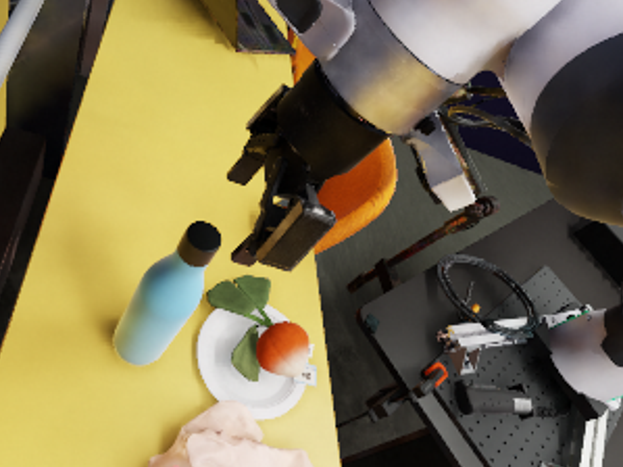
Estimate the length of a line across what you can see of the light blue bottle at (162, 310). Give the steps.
Physical size ≈ 6.5 cm
Edges: (132, 296), (185, 322)
Size in the image = √((185 − 132)² + (322 − 296)²) = 59 px
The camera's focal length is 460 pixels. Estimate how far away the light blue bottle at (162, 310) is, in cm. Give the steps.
Distance from the camera = focal length × physical size / size in the image = 460 × 6.5 / 59 = 50.7 cm
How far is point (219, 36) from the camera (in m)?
1.154
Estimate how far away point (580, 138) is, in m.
0.208
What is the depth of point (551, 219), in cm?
135.1
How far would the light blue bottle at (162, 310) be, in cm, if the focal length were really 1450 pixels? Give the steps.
Distance from the camera = focal length × physical size / size in the image = 1450 × 6.5 / 59 = 159.7 cm
